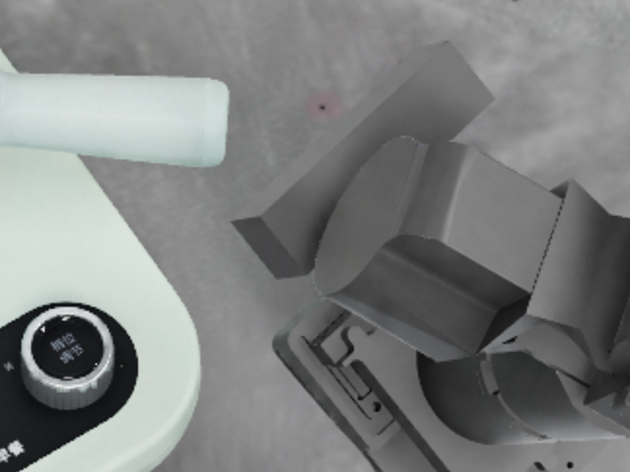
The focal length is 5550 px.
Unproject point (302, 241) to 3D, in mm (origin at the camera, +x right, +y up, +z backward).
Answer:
(-4, -2, -1792)

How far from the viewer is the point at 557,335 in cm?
174.3

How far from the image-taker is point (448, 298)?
5.684 feet

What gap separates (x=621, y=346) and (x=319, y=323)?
0.574ft

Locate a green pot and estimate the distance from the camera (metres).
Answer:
(45,107), 1.961 metres

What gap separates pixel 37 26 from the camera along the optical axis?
211.3cm

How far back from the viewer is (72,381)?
1.964 meters

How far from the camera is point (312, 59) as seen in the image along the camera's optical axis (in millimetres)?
2112

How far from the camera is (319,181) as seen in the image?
179.6 centimetres

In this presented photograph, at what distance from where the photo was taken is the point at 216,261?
6.797 feet

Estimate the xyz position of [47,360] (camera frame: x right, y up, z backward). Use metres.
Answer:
(-0.095, -0.044, -1.968)

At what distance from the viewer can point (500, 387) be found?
70.34 inches
